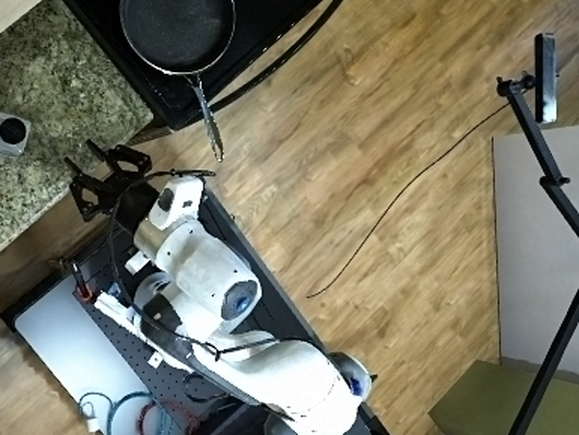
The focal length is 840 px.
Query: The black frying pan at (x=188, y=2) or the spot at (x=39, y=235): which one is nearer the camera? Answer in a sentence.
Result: The black frying pan at (x=188, y=2) is nearer.
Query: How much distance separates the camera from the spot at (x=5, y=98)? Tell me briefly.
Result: 1.82 m.
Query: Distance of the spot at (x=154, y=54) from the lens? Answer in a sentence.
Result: I'd say 1.90 m.
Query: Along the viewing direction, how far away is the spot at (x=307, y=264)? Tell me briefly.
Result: 3.18 m.
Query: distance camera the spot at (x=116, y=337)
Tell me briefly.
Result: Looks like 2.04 m.
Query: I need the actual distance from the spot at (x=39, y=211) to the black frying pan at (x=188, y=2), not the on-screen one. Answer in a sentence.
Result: My estimate is 0.59 m.
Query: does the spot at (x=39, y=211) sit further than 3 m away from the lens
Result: no
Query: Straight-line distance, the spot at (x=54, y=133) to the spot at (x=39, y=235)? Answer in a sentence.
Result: My estimate is 0.96 m.
